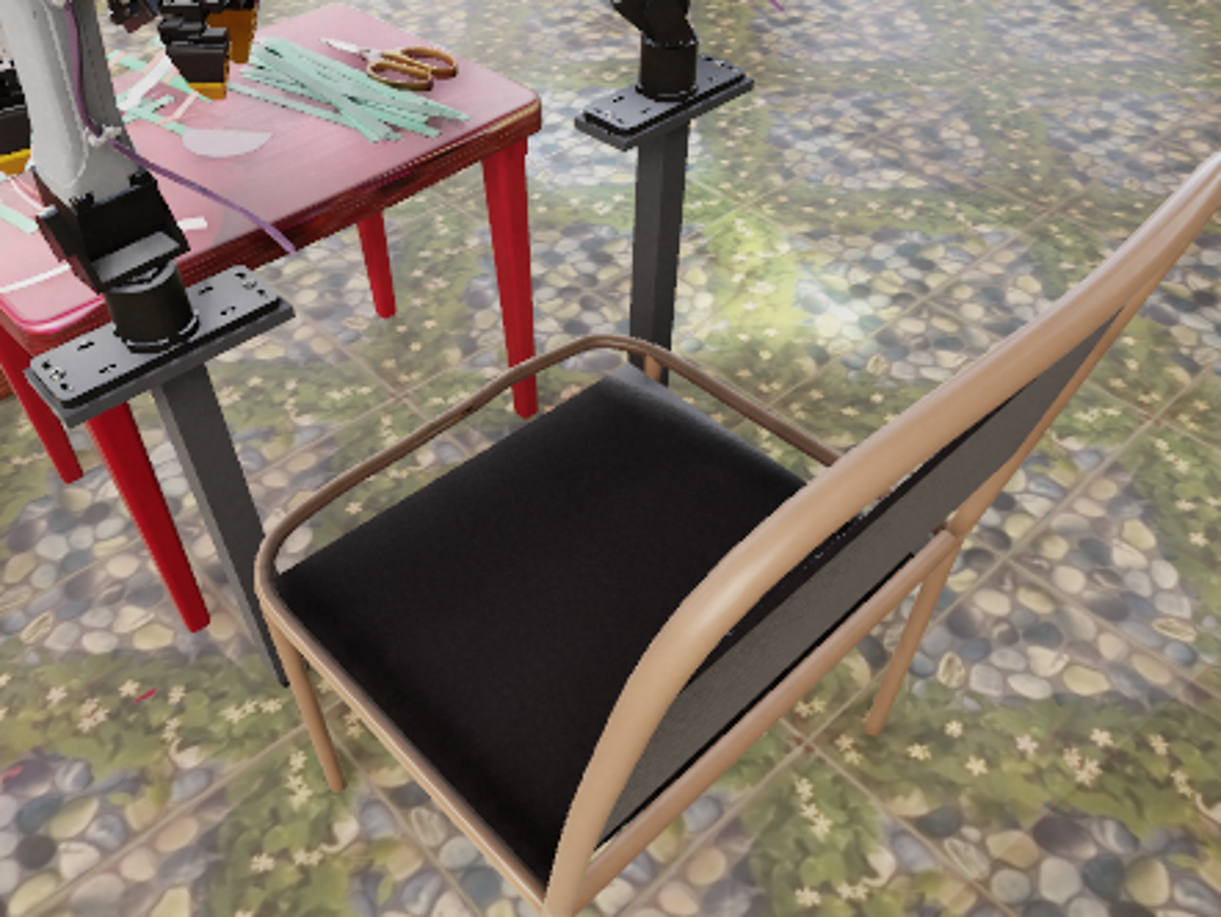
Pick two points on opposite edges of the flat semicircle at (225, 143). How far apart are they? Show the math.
True span ≈ 9.2 cm
Opposite edges: (182, 141), (264, 145)
Apparent span = √((264 - 182)² + (145 - 141)²) = 82 px
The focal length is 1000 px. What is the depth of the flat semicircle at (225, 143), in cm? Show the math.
Distance from the camera = focal length · true span / apparent span = 1000 · 9.2 / 82 = 112.2 cm
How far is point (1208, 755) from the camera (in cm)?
111.2
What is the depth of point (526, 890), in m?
0.69
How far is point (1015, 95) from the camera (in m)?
2.19
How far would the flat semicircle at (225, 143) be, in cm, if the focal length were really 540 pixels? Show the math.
Distance from the camera = focal length · true span / apparent span = 540 · 9.2 / 82 = 60.6 cm
